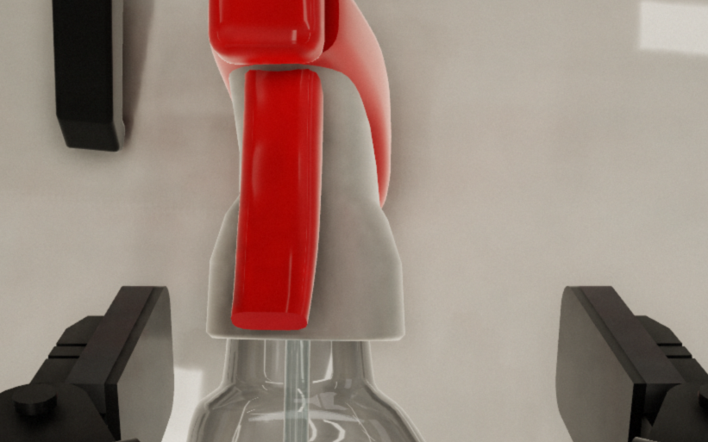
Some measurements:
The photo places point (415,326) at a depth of 0.215 metres.
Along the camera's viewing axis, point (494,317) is 0.216 metres out.
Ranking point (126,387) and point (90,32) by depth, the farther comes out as point (90,32).
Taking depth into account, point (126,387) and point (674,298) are 0.136 metres apart.
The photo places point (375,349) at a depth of 0.214 metres.
